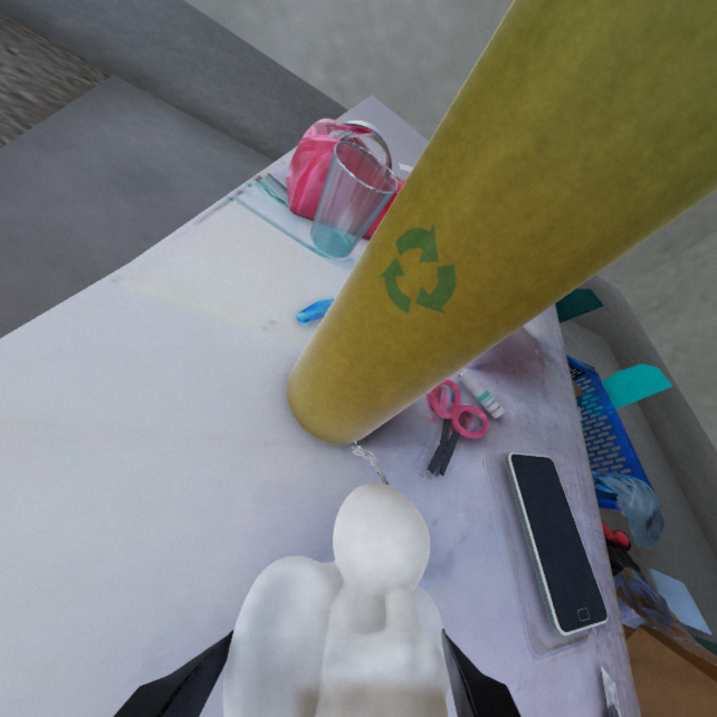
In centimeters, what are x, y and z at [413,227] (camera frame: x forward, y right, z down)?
(12.6, 2.3, -5.3)

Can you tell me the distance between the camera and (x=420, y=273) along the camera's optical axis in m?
0.129

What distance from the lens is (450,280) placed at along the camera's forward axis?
4.84 inches

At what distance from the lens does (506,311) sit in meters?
0.126

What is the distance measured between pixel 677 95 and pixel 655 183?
0.020 meters

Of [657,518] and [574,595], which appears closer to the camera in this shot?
[574,595]

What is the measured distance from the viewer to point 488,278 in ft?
0.380

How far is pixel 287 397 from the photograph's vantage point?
0.264 m

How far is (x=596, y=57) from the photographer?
74 millimetres

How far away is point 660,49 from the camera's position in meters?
0.067

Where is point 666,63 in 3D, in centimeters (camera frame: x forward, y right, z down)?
(6.8, 7.0, -6.7)

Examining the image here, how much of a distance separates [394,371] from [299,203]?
0.977ft

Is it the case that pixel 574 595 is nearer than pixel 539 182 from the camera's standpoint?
No

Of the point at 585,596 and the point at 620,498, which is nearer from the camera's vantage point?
the point at 585,596

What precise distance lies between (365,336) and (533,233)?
90 mm

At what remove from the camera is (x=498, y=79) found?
9.2 centimetres

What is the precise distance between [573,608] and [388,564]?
274 millimetres
